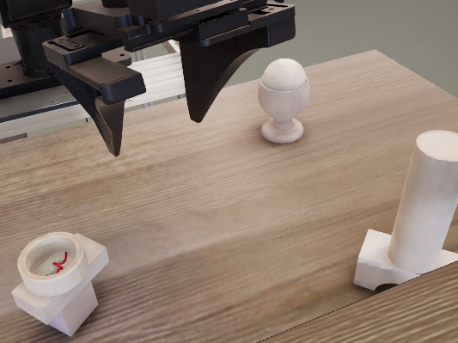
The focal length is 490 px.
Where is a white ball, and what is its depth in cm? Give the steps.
Pixel: (282, 76)
Opposite edges: (263, 75), (305, 75)
Span in pixels = 305 − 263 = 42 px
Actual span ≈ 3.9 cm
Distance from the camera = focal length × actual span / span in pixels = 490 × 3.9 / 42 = 45.5 cm
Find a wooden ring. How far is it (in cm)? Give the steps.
Pixel: (70, 244)
Opposite edges: (22, 277), (84, 250)
Span in pixels = √((84 − 22)² + (277 − 250)²) = 68 px
Actual span ≈ 4.1 cm
Distance from the camera = focal length × actual span / span in pixels = 490 × 4.1 / 68 = 29.5 cm
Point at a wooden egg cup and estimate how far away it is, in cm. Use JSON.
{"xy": [296, 99], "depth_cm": 45.6}
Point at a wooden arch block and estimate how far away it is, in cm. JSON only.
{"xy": [369, 267], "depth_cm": 33.3}
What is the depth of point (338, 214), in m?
0.406
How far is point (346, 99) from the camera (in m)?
0.544
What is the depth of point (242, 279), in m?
0.362
